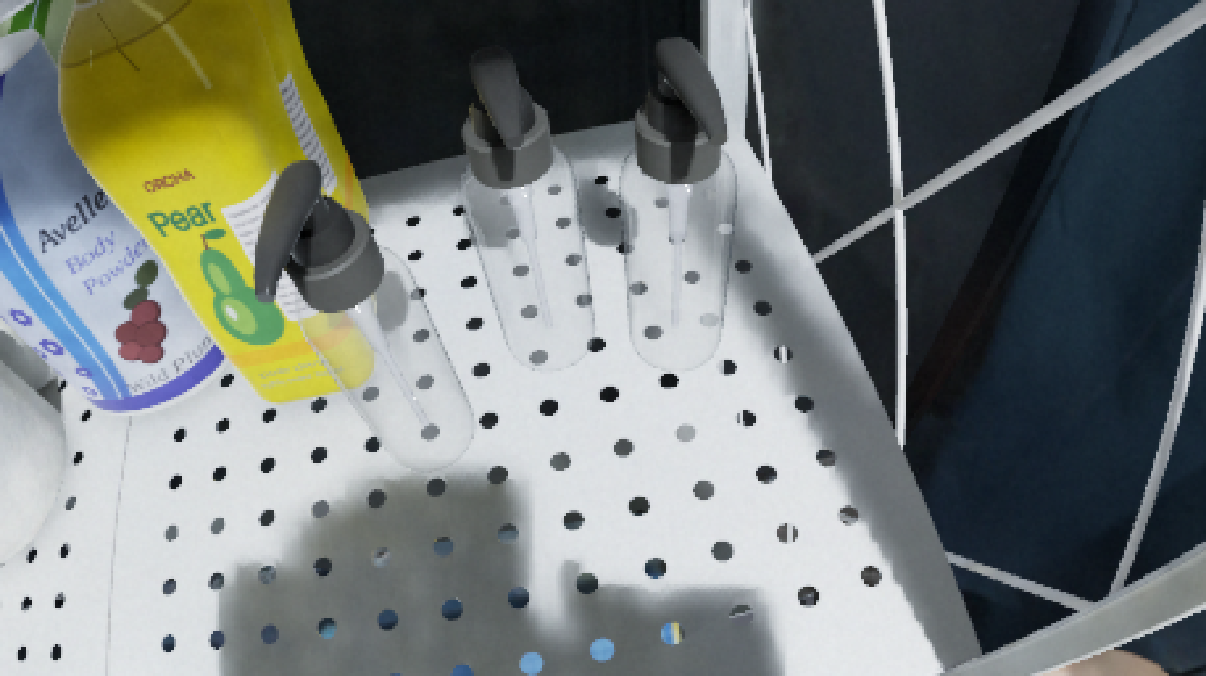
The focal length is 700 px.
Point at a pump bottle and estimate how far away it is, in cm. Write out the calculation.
Location: (664, 214)
Edge pixels: (621, 203), (736, 203)
Size in pixels = 736 - 621 = 115 px
True size ≈ 3.7 cm
Depth = focal length · true size / size in pixels = 700 · 3.7 / 115 = 22.5 cm
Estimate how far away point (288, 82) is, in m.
0.244
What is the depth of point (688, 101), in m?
0.171
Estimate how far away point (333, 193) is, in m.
0.289
